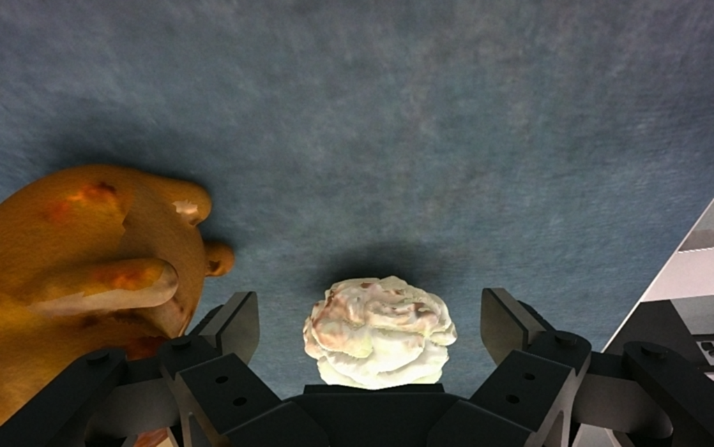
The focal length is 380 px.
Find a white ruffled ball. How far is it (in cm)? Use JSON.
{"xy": [409, 338], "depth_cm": 27.2}
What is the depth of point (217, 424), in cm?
6.4
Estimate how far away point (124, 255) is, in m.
0.202
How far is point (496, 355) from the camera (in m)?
0.129
